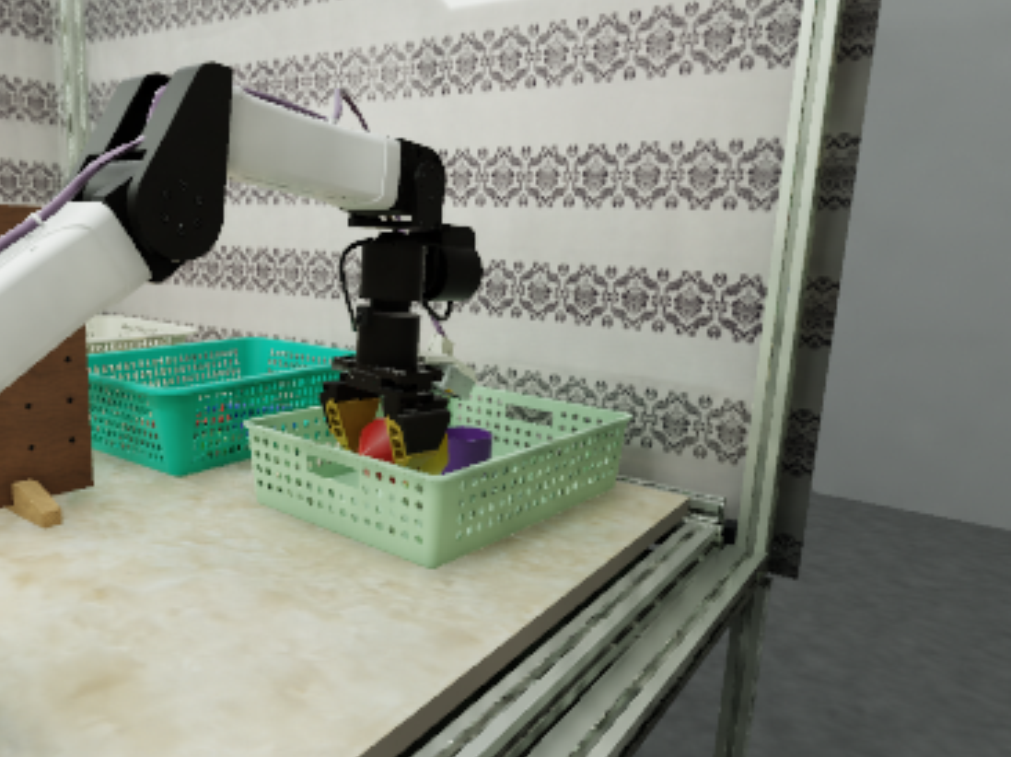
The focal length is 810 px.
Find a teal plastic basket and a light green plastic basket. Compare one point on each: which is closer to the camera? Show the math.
Teal plastic basket: at (180, 462), depth ~ 86.4 cm
Light green plastic basket: at (498, 509), depth ~ 70.5 cm
Compare the depths: 70.5 < 86.4
Closer: light green plastic basket
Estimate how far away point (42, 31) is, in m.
1.39
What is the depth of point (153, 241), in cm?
48.1
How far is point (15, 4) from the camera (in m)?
1.34
